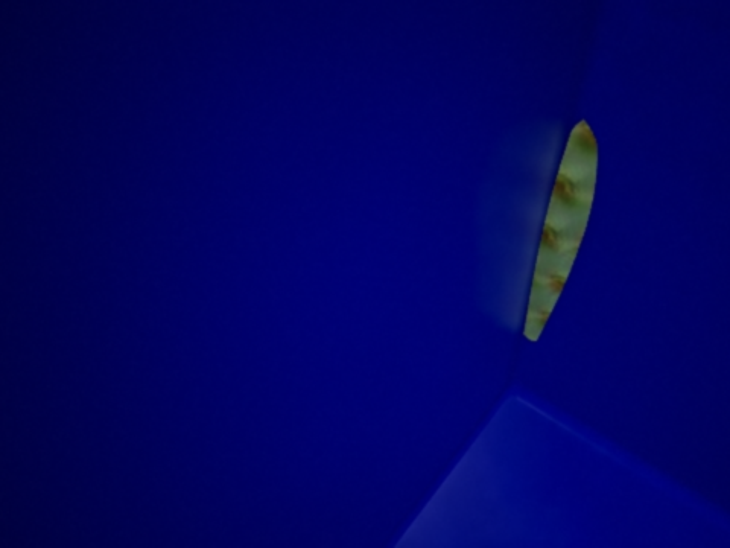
1. The spot at pixel (300, 128) and the spot at pixel (523, 256): which one is nearer to the camera?
The spot at pixel (300, 128)
2. The spot at pixel (592, 515) and the spot at pixel (476, 226): which one is nearer to the camera?
The spot at pixel (476, 226)
3. The spot at pixel (361, 466) and the spot at pixel (253, 372): which one is nearer to the camera?
The spot at pixel (253, 372)
4. Distance of the spot at pixel (568, 521) from the lens?
About 0.823 metres
5. Between the spot at pixel (592, 515) and the spot at pixel (523, 256), what's the distance?
About 0.347 metres
